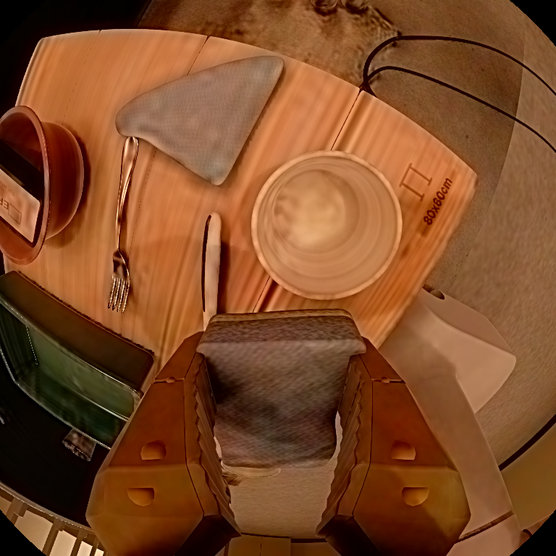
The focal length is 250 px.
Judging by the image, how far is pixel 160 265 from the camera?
0.239 meters

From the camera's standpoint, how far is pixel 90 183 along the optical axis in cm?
20.2

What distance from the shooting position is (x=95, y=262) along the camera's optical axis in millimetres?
240

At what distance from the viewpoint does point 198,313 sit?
0.260 m

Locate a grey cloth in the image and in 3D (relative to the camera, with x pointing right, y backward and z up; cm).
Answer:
[187,112], at (-7.7, -17.0, 14.1)

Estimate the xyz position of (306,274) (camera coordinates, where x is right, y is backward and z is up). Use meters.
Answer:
(0.021, -0.186, 0.003)

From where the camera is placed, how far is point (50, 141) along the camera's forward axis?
12.5cm

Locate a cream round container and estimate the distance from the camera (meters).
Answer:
(300, 237), 0.219 meters

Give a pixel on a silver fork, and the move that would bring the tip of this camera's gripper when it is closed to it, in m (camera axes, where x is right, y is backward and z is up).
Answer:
(130,156), offset (-0.141, -0.072, 0.151)

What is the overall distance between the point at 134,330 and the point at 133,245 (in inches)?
4.57

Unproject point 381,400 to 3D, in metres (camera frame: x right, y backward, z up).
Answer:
(0.031, -0.064, -0.036)

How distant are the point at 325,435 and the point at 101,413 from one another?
1.565 ft

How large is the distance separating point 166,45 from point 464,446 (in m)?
0.665

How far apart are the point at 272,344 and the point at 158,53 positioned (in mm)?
269

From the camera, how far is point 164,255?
0.769 feet

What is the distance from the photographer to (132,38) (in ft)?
0.448

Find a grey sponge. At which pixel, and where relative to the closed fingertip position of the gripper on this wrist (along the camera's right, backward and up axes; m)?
[273, 418], offset (-0.002, 0.012, -0.032)

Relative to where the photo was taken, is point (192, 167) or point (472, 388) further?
point (472, 388)

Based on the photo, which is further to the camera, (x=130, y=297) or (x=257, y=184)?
(x=130, y=297)

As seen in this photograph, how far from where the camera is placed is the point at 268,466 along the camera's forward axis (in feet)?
0.425

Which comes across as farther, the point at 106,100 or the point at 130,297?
the point at 130,297
